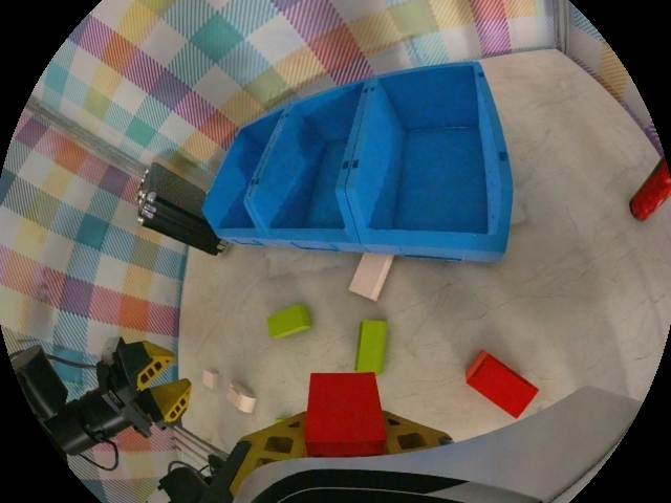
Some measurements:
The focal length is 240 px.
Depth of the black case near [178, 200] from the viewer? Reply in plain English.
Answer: Looking through the camera, the black case near [178, 200] is about 39.0 cm away.
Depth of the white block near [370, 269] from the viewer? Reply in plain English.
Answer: Looking through the camera, the white block near [370, 269] is about 27.8 cm away.
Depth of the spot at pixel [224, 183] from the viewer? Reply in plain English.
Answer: Looking through the camera, the spot at pixel [224, 183] is about 41.1 cm away.
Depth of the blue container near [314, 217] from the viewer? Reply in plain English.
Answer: Looking through the camera, the blue container near [314, 217] is about 38.2 cm away.
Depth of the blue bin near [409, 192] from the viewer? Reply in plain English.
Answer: Looking through the camera, the blue bin near [409, 192] is about 31.0 cm away.
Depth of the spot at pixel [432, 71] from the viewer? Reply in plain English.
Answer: Looking through the camera, the spot at pixel [432, 71] is about 22.3 cm away.
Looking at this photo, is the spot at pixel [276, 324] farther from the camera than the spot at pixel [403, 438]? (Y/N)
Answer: Y.
